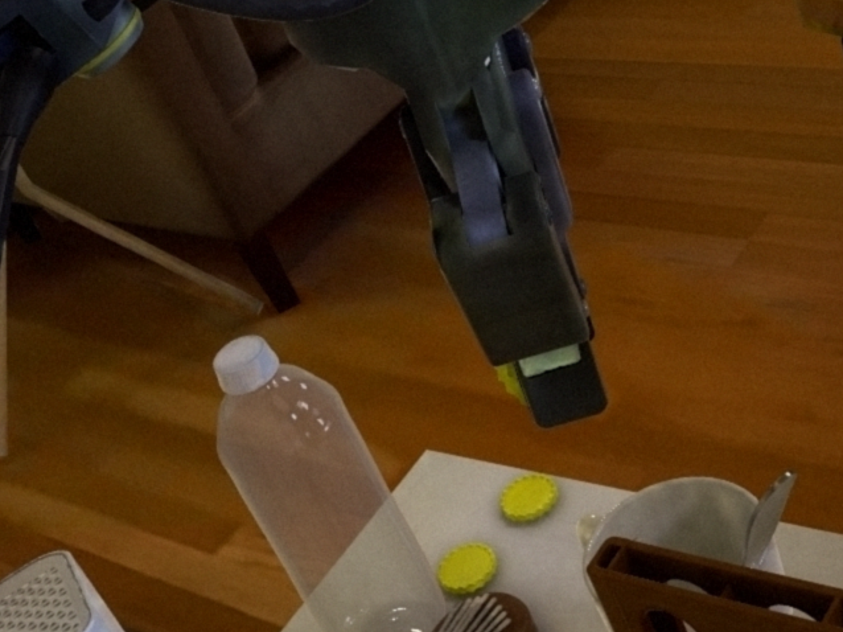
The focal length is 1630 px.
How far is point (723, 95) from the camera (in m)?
2.398
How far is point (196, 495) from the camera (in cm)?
209.4
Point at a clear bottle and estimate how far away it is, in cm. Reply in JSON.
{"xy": [340, 534], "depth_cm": 77.0}
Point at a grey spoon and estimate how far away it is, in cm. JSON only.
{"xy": [768, 522], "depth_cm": 62.1}
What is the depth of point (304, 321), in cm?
232.6
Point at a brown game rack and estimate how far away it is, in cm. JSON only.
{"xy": [745, 631], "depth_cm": 45.6}
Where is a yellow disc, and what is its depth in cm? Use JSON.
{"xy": [526, 493], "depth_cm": 89.6}
